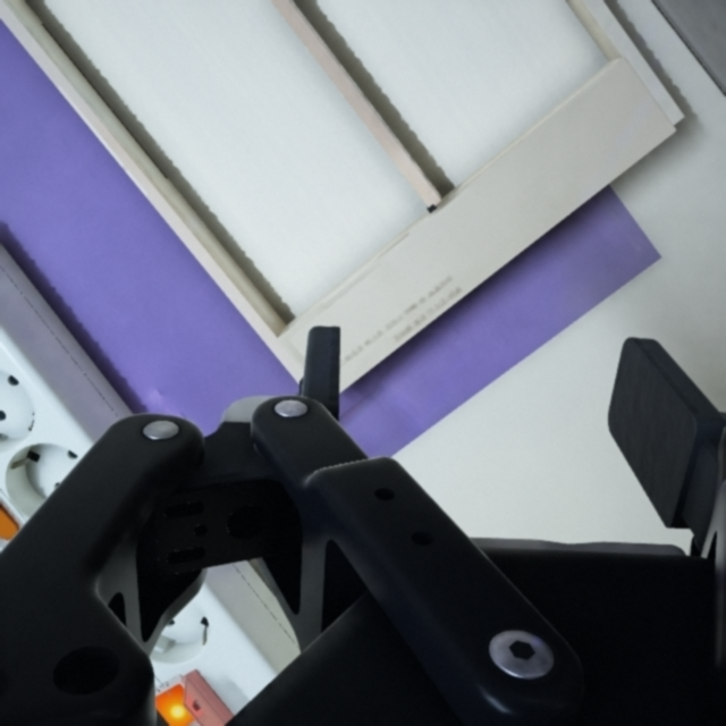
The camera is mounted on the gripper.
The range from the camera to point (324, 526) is 9.8cm.
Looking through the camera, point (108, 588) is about 9.2cm away.
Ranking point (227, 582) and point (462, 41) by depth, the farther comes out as point (227, 582).
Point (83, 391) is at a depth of 35.8cm.
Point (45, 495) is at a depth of 37.1cm.
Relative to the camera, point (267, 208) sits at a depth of 34.8cm.
